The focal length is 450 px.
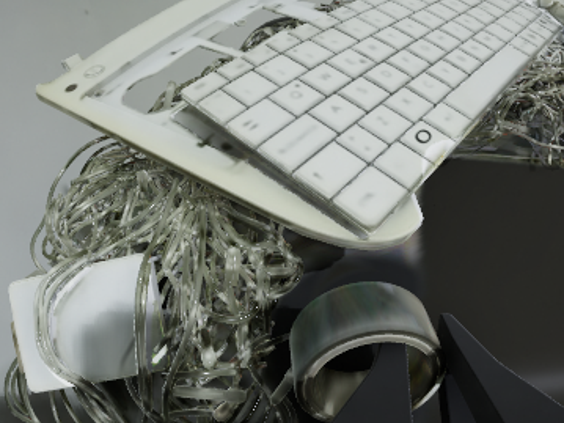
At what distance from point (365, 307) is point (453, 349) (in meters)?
0.024

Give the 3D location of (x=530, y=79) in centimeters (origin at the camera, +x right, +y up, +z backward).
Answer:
(14.2, 8.1, -23.0)

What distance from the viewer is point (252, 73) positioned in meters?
0.172

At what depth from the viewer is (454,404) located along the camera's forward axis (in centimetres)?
10.3

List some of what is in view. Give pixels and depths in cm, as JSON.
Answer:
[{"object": "white keyboard", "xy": [457, 24], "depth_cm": 21.5}, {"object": "white laptop top cover", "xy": [206, 14], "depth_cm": 24.0}]

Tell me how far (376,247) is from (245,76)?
84 millimetres

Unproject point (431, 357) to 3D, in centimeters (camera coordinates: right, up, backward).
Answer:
(3.6, -3.6, -10.3)

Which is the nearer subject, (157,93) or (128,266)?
(128,266)

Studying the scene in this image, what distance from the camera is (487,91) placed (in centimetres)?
17.9

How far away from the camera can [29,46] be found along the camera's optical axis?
1.301ft

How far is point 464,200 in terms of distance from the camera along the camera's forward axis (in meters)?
0.207

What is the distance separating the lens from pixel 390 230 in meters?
0.139

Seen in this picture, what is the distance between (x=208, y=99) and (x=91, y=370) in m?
0.102

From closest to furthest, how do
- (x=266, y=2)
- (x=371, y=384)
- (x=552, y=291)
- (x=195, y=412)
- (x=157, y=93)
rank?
1. (x=371, y=384)
2. (x=195, y=412)
3. (x=552, y=291)
4. (x=266, y=2)
5. (x=157, y=93)

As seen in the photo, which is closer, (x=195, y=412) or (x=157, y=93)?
(x=195, y=412)

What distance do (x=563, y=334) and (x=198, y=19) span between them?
9.43 inches

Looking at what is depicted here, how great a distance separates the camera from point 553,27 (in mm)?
235

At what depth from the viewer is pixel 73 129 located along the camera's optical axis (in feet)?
1.616
